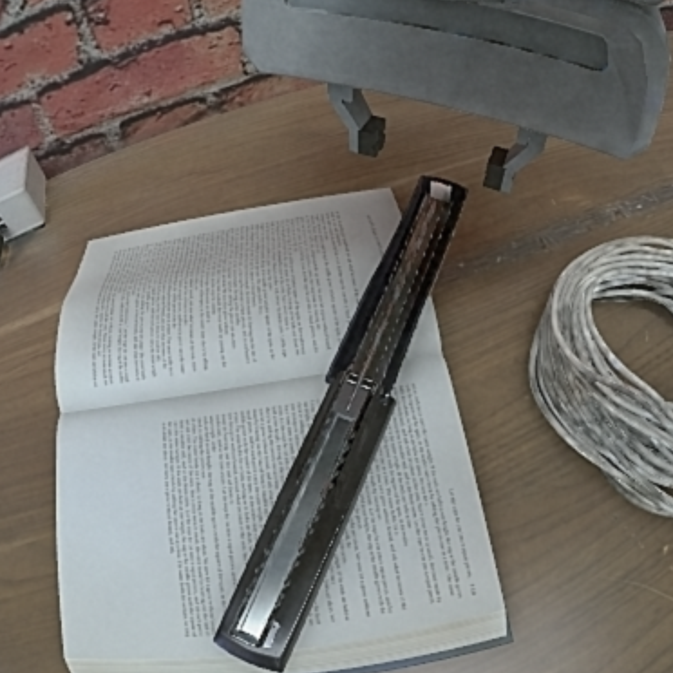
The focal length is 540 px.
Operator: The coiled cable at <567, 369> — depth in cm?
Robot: 28.4cm
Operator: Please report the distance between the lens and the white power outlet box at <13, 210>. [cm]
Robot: 39.2cm
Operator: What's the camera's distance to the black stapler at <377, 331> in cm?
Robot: 28.0cm
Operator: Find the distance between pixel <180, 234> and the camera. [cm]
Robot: 37.1cm
